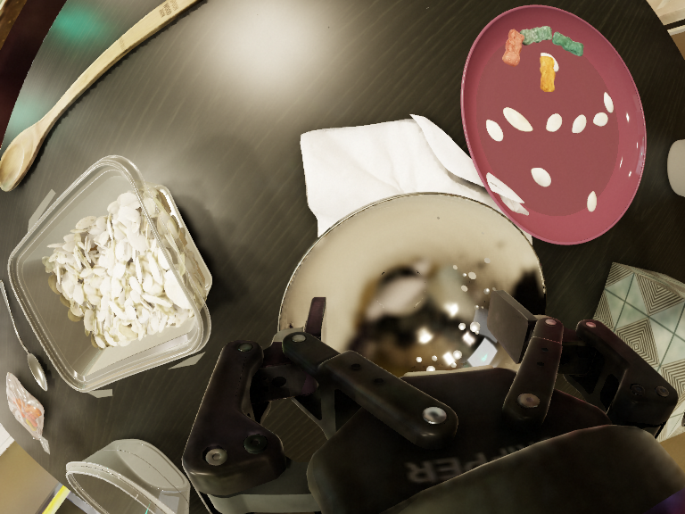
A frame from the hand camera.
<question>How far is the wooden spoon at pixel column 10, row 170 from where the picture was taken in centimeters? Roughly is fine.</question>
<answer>20</answer>
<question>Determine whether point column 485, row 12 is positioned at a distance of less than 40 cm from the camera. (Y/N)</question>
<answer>Y</answer>
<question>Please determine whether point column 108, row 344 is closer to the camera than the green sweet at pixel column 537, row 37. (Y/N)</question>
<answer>N</answer>
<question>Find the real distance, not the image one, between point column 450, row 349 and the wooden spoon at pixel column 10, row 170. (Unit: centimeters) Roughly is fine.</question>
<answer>44</answer>
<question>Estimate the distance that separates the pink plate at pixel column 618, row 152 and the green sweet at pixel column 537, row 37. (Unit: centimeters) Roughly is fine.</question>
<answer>12</answer>
